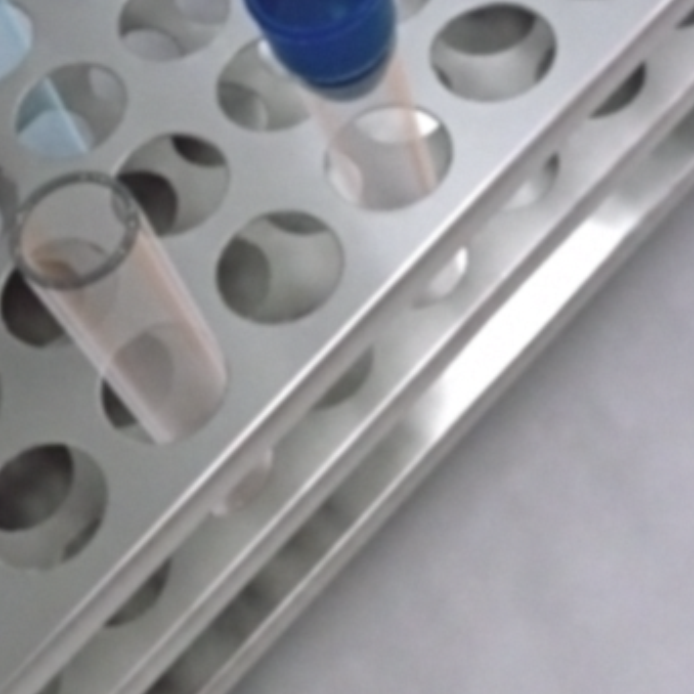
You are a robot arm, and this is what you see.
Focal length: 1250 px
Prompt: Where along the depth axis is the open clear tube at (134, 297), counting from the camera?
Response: Estimated at 14.1 cm.

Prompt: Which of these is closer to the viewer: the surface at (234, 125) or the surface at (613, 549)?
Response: Pretty sure it's the surface at (234, 125).

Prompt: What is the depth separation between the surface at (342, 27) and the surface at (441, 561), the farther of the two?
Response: The gap is 9.9 cm.

